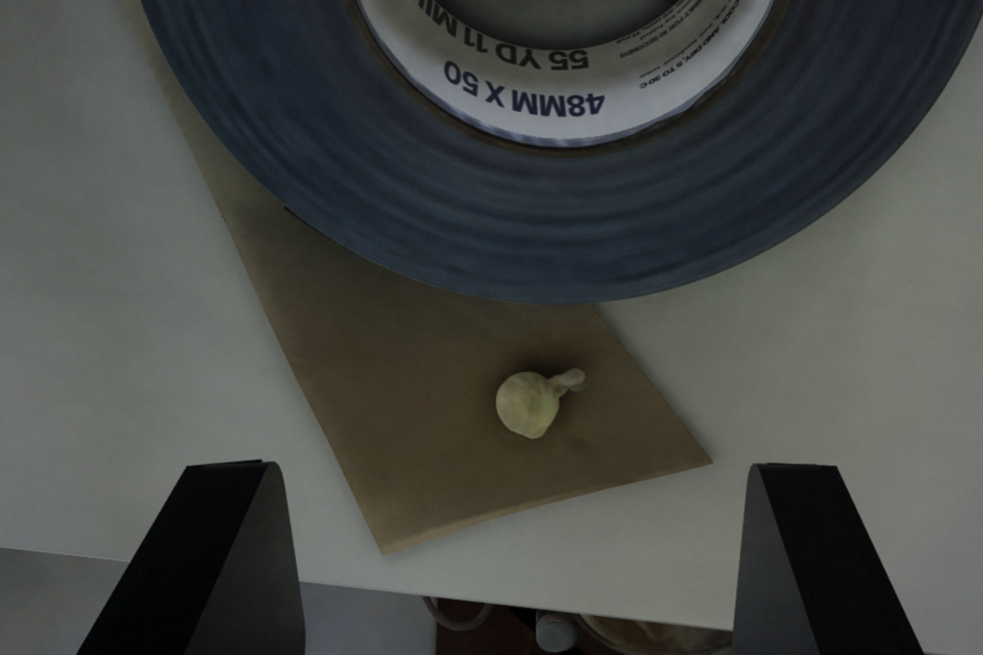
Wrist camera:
(1) By how much, and which way, is the surface at (x=379, y=350) off to the side of the gripper? In centimeters, please. Round it. Don't use digits.
Solution: four centimetres left
(2) What's the z-distance of the surface at (x=379, y=350) from the camera? In centimeters, please. Round it. Don't use digits.
Solution: twenty-nine centimetres
(3) With respect to the gripper, is the surface at (x=34, y=412) located on the left or on the right?
Solution: left
(4) From the jaws, how far left or right is the surface at (x=288, y=493)? In centimeters, please. Round it. Don't use digits.
Solution: seven centimetres left
